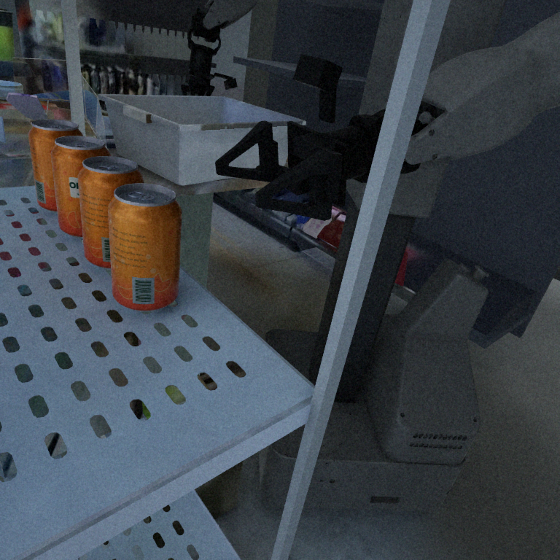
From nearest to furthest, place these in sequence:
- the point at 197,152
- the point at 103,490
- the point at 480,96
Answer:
the point at 103,490 < the point at 480,96 < the point at 197,152

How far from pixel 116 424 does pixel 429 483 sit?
98.8 centimetres

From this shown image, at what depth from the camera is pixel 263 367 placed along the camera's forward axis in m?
0.376

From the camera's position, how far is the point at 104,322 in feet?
1.301

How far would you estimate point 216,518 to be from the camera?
108.1cm

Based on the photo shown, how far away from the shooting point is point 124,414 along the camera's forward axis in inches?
12.20

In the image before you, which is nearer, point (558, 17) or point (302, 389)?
point (302, 389)

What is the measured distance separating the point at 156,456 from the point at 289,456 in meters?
0.772

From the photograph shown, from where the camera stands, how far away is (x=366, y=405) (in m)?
1.172

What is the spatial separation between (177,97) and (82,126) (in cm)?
40.5

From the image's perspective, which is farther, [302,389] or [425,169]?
[425,169]

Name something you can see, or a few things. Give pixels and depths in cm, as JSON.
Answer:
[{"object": "white rack", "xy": [71, 524], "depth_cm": 23.9}]

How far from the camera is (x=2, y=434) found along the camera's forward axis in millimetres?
281

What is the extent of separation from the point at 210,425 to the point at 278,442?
0.761 metres

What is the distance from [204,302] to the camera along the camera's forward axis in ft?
1.473

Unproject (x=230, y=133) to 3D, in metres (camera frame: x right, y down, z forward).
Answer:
(-0.098, -0.287, 0.836)

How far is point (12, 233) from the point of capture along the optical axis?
51.6cm

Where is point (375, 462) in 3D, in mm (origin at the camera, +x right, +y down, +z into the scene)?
(225, 432, 1011)
